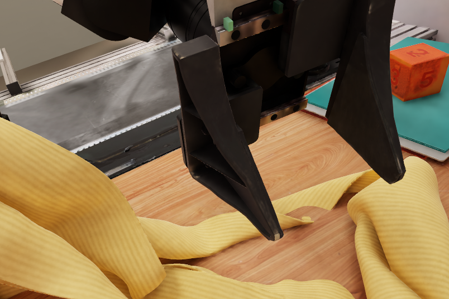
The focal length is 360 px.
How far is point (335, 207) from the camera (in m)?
0.44
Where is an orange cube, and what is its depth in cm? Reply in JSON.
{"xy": [411, 72], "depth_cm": 52.7}
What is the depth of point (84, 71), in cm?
98.2
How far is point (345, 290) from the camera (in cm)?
35.5
